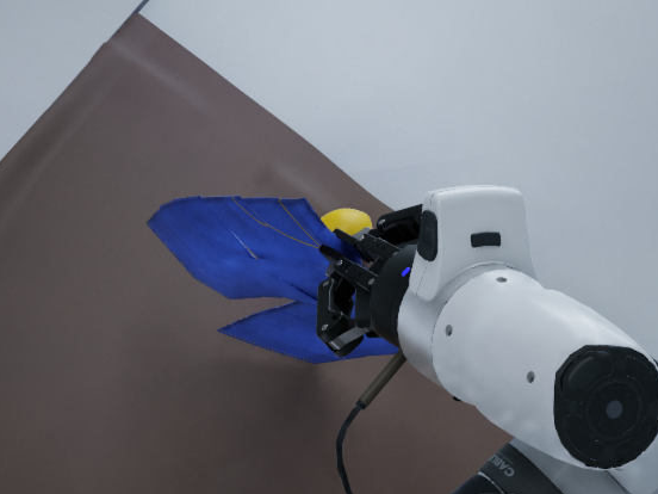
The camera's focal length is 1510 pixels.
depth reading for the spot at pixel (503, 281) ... 3.0 feet
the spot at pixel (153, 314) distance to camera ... 5.7 feet
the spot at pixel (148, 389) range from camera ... 5.6 feet
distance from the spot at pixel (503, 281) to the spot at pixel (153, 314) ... 2.9 feet
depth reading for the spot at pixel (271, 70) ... 6.0 feet
